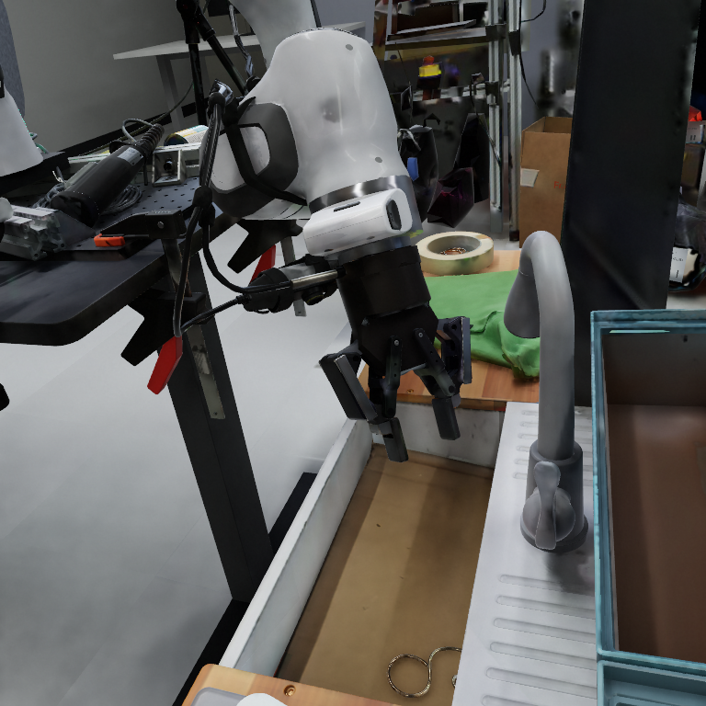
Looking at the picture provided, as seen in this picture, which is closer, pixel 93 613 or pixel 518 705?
pixel 518 705

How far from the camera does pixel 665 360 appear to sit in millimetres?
424

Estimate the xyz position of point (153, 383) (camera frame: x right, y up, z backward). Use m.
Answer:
(-0.237, -0.036, -0.765)

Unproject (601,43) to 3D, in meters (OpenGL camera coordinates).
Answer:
(0.179, 0.223, -0.466)

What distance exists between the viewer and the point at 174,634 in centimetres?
113.5

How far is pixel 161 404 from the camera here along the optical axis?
5.908 ft

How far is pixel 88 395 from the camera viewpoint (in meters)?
1.89

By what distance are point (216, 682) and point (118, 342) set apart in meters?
1.91

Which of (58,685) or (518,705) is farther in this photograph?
(58,685)

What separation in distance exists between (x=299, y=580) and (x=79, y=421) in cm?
142.3

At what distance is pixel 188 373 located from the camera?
2.905 ft

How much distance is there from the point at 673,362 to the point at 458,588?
10.77 inches

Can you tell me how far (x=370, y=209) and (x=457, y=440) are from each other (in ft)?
1.03

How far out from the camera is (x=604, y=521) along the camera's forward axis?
282 mm

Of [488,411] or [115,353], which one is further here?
[115,353]

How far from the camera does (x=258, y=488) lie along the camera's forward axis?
144.4cm

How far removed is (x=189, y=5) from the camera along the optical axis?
0.98 meters
